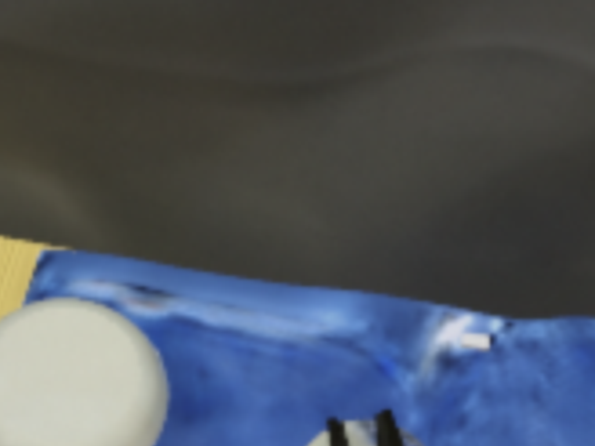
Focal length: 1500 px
Query: Who is nearer to the camera, the spot at pixel (437, 342) or the white teapot at (34, 415)?
A. the spot at pixel (437, 342)
B. the white teapot at (34, 415)
Result: B. the white teapot at (34, 415)
Query: Who is nearer to the camera, the spot at pixel (63, 324) or the spot at pixel (360, 302)?
A. the spot at pixel (63, 324)
B. the spot at pixel (360, 302)
Result: A. the spot at pixel (63, 324)
Query: Who is nearer to the camera, the spot at pixel (495, 433) or the spot at pixel (85, 411)?
A. the spot at pixel (85, 411)
B. the spot at pixel (495, 433)
Result: A. the spot at pixel (85, 411)
